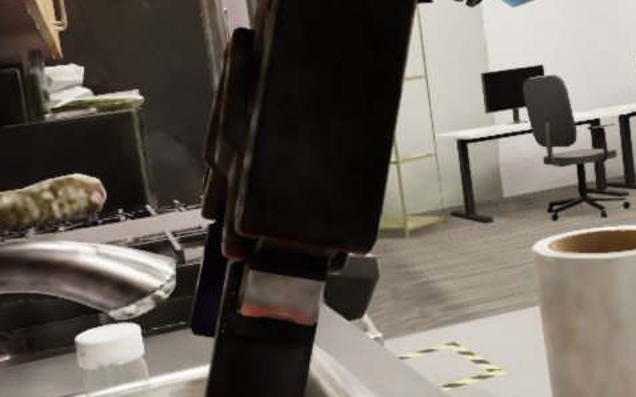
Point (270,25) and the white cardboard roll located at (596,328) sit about 169 mm from each other.
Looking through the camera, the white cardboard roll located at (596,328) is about 267 mm away.
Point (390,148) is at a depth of 153 mm.
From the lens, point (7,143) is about 1737 mm away.
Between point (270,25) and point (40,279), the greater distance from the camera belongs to point (40,279).
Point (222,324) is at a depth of 174 mm.
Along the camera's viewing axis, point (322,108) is 150 mm out.
